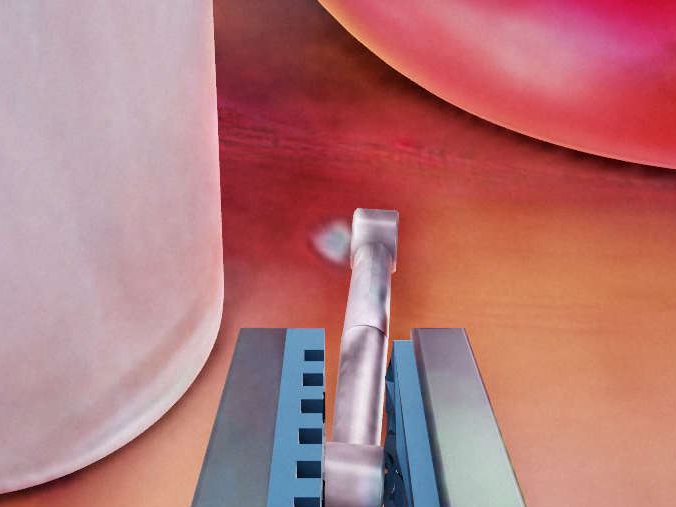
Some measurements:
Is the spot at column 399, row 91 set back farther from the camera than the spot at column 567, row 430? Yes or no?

yes

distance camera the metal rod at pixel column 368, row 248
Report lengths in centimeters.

About 11.3 centimeters from the camera.

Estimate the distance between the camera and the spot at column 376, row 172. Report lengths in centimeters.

18.6 centimeters, roughly.

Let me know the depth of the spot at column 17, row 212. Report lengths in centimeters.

That's 8.3 centimeters.

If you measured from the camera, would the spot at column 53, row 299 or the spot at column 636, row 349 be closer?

I'd say the spot at column 53, row 299.

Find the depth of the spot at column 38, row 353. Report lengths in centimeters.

It's about 9.9 centimeters away.

